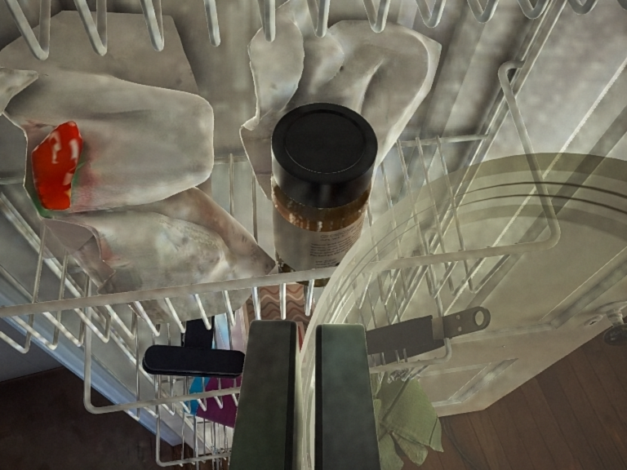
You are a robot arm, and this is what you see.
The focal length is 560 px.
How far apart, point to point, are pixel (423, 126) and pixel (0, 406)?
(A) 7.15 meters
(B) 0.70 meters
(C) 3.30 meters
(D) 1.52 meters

(D) 1.52 meters

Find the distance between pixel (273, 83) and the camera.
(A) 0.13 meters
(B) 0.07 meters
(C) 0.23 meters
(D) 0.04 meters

(C) 0.23 meters

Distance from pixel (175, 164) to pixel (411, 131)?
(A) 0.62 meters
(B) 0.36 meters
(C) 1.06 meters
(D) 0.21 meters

(D) 0.21 meters

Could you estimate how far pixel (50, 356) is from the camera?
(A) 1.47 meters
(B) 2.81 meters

(A) 1.47 meters

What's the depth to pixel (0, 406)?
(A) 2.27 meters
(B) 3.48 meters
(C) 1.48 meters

(C) 1.48 meters

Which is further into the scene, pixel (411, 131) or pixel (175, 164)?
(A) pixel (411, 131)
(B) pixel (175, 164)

(A) pixel (411, 131)

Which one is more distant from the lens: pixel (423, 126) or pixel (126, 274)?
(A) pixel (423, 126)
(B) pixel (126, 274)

(A) pixel (423, 126)

